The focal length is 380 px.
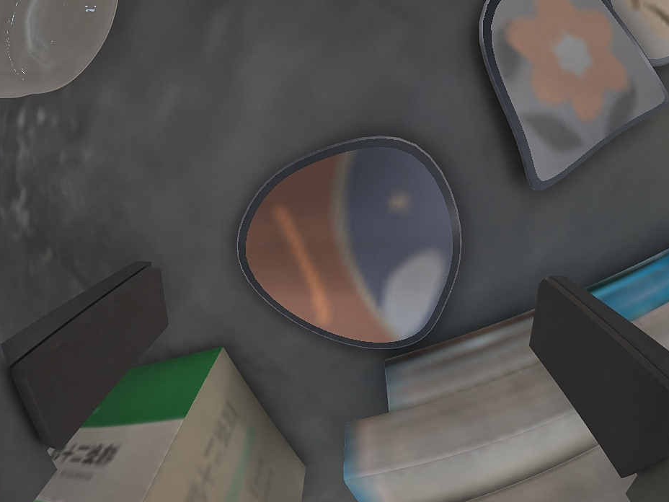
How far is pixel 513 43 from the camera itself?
0.287ft

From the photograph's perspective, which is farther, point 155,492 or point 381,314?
point 381,314

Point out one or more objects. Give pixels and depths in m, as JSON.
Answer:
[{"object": "grey orange flower disc", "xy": [590, 58], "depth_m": 0.085}, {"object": "orange blue rounded disc", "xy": [316, 244], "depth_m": 0.114}]

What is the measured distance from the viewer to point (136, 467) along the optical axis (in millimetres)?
82

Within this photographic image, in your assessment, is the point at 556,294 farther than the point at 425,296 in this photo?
No

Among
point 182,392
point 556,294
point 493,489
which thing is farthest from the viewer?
point 182,392

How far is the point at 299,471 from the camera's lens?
0.151m

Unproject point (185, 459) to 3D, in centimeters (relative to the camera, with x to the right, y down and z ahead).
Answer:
(-4.3, 6.0, 9.1)

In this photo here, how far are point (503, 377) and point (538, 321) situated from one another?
0.111ft

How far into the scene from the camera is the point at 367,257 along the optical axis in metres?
0.113

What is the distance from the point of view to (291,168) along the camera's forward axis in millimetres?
108

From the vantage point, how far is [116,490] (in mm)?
75

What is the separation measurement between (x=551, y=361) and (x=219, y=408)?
10.3 centimetres

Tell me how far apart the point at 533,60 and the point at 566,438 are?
104mm

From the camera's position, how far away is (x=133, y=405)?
11.4cm

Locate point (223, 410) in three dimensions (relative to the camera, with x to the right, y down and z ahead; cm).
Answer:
(-3.8, 5.5, 11.9)

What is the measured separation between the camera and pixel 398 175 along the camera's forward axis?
0.345ft
